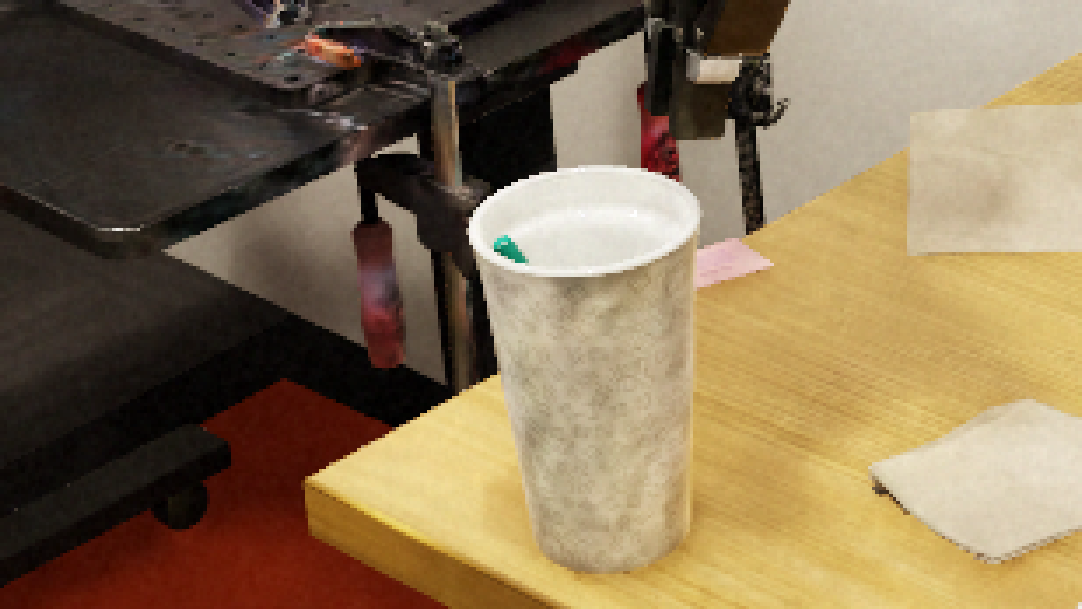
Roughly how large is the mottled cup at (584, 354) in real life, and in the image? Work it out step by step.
Actual size ≈ 16.2 cm
Endpoints: (584, 168), (584, 574)
Size in pixels = 574 - 168 = 406 px
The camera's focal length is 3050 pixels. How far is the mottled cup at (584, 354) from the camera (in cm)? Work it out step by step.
Depth = focal length · actual size / size in pixels = 3050 · 16.2 / 406 = 121.7 cm
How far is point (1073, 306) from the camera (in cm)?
141.4
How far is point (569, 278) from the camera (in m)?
1.150
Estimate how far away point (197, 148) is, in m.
1.491
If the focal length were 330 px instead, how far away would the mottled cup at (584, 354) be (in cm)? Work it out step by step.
Depth = focal length · actual size / size in pixels = 330 · 16.2 / 406 = 13.2 cm
